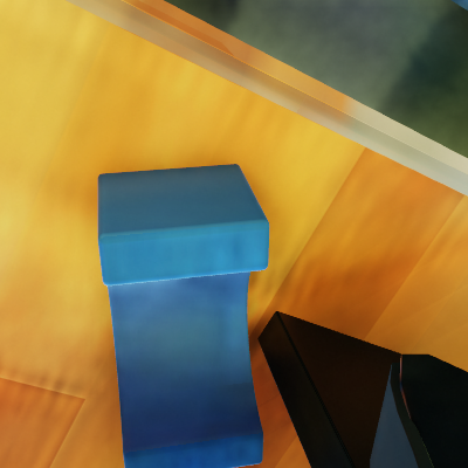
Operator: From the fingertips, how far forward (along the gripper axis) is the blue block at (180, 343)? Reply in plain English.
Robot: Along the tool axis, the blue block at (180, 343) sits beyond the tool tip by 4.7 cm.
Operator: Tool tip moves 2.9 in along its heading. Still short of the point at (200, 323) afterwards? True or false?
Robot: False
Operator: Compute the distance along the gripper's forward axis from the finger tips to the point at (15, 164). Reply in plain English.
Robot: The along-axis distance from the fingertips to the point at (15, 164) works out to 5.4 cm.
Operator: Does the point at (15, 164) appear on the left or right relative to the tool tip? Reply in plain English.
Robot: Measured against the claw, the point at (15, 164) lies left.
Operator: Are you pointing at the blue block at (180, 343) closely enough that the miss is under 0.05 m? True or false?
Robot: True
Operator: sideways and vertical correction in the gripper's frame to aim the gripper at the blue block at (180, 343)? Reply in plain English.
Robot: Aligning the claw with the blue block at (180, 343) in the end effector's frame takes 0.4 cm to the left and 2.5 cm down.
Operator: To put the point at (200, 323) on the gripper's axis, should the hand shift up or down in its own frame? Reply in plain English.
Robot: To aim directly at the point at (200, 323), the end effector must shift, in its own frame, down.
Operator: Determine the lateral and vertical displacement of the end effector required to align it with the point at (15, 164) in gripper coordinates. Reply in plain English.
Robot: The sideways and vertical offset from the gripper's axis to the point at (15, 164) is 3.6 cm to the left and 1.5 cm up.
